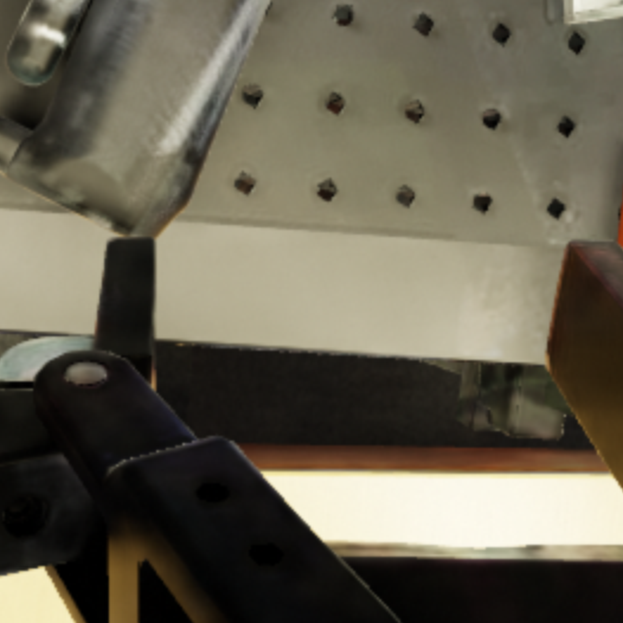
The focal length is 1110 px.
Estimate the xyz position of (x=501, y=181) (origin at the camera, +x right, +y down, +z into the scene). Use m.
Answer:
(0.057, -0.040, 0.351)

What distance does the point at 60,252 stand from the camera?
1.046ft

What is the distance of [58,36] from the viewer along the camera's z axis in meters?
0.27

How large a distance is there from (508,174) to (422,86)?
39 mm

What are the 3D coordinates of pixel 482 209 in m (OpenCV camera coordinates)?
(0.052, -0.032, 0.354)

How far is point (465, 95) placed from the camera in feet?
1.13

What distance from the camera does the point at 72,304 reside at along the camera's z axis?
32.2 centimetres

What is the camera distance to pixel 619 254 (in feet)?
0.54

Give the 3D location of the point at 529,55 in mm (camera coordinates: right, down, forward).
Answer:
(65, -78, 349)

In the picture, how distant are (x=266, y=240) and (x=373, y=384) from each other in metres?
0.85

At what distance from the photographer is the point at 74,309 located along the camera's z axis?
1.058ft

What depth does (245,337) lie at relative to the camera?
0.34 meters

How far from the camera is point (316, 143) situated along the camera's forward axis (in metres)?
0.33

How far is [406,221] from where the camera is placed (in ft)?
1.12

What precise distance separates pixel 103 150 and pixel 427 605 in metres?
0.20

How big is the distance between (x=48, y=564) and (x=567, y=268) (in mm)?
88
